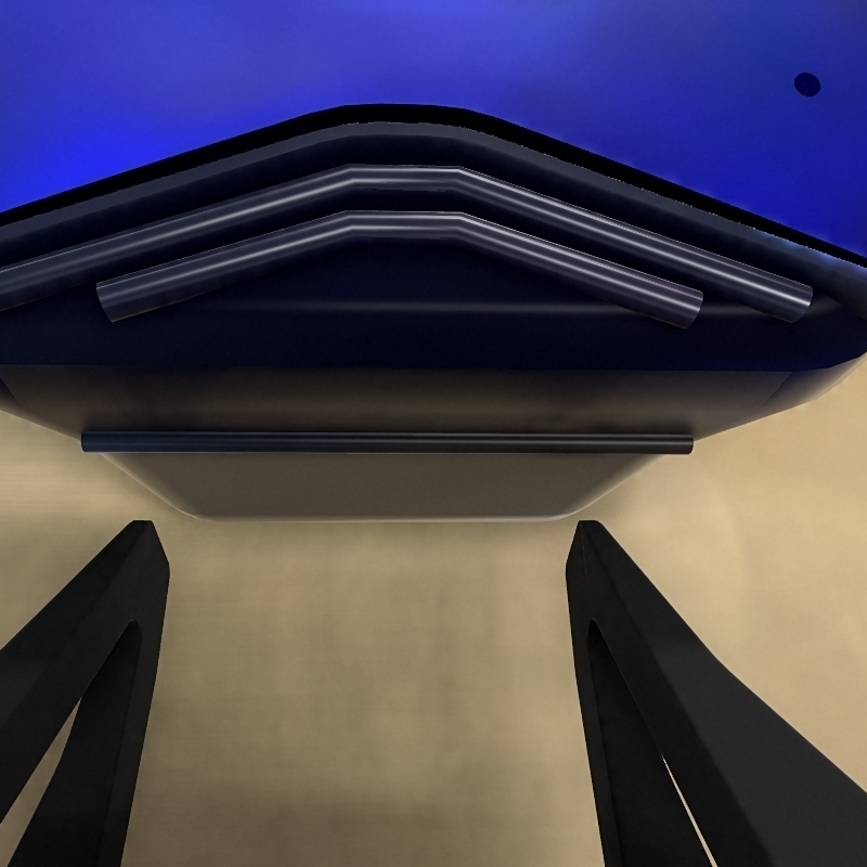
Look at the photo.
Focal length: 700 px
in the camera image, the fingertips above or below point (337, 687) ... above
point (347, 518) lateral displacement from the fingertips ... left: 0.7 cm
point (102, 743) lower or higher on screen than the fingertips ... lower
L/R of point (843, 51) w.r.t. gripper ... right
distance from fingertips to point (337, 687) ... 6.5 cm
